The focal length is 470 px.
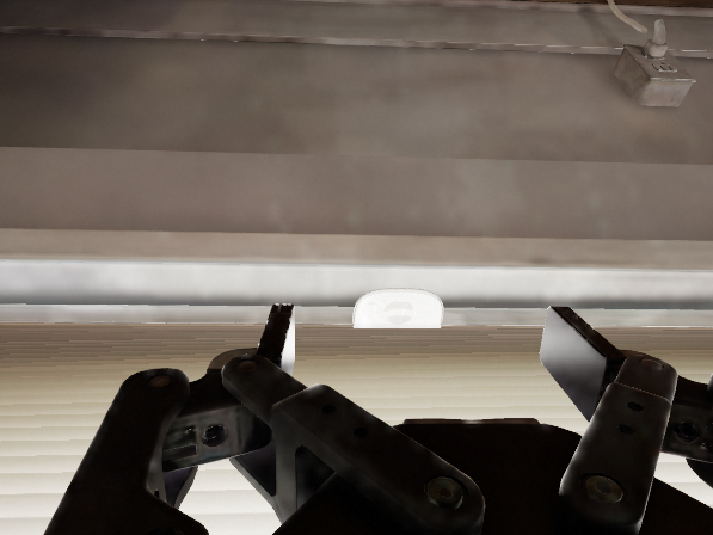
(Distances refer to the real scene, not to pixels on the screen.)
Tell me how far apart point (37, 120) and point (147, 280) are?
49.1cm

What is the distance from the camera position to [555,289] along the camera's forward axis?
0.983 feet

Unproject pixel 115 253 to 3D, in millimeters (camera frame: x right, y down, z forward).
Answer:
(-145, -8, 282)

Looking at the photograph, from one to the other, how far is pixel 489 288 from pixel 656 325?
0.340ft

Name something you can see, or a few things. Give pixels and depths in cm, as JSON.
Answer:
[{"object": "wall socket", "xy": [669, 73], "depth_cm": 67.0}, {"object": "plug", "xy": [655, 49], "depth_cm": 68.9}]

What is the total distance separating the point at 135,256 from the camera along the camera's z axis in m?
0.281

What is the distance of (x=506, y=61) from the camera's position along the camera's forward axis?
2.538 feet

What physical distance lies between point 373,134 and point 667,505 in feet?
1.944

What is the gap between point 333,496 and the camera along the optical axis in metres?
0.078

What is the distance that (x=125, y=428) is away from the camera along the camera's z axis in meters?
0.089

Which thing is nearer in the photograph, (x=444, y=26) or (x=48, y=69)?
(x=48, y=69)

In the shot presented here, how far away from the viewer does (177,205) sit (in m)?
0.371

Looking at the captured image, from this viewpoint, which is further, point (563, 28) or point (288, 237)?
point (563, 28)

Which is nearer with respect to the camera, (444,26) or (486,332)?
(486,332)

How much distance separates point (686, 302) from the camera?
31.1 cm

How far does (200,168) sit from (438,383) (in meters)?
0.272

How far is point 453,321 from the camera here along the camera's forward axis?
0.284 m

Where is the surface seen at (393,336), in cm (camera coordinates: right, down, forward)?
(2.2, 4.1, 27.7)
